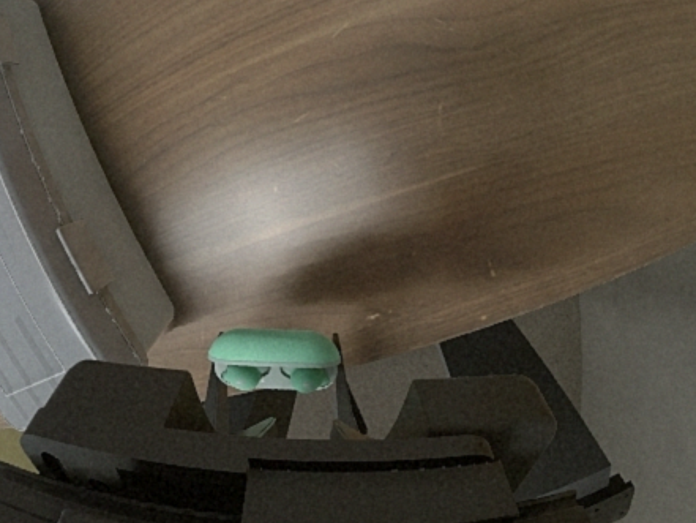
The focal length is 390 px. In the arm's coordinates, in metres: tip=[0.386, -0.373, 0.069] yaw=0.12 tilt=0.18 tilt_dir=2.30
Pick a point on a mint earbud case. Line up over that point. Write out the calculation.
Mint earbud case: pixel (294, 353)
Where the gripper would land: (310, 391)
Error right in the image ≈ -0.007 m
Error up in the image ≈ 0.027 m
Image right, in the arm's axes = (cos(yaw), sin(yaw)) = (cos(0.12), sin(0.12)) = (0.993, 0.120)
Image up, in the arm's axes = (-sin(yaw), cos(yaw)) = (-0.120, 0.993)
Move = error right × image right + error up × image up = -0.007 × (0.993, 0.120) + 0.027 × (-0.120, 0.993) = (-0.010, 0.026) m
New position = tip + move = (0.386, -0.373) + (-0.010, 0.026) = (0.376, -0.347) m
Length of the move = √((-0.010)² + 0.026²) = 0.028 m
Lined up before the move (within 0.02 m)? 0.028 ≥ 0.02, so no
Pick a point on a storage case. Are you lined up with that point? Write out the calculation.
Storage case: pixel (46, 221)
Where the gripper would land: (310, 391)
Error right in the image ≈ -0.142 m
Error up in the image ≈ 0.075 m
Image right, in the arm's axes = (cos(yaw), sin(yaw)) = (cos(0.12), sin(0.12)) = (0.993, 0.120)
Image up, in the arm's axes = (-sin(yaw), cos(yaw)) = (-0.120, 0.993)
Move = error right × image right + error up × image up = -0.142 × (0.993, 0.120) + 0.075 × (-0.120, 0.993) = (-0.150, 0.057) m
New position = tip + move = (0.386, -0.373) + (-0.150, 0.057) = (0.236, -0.316) m
Length of the move = √((-0.150)² + 0.057²) = 0.160 m
Lined up (within 0.02 m)? 0.160 ≥ 0.02, so no
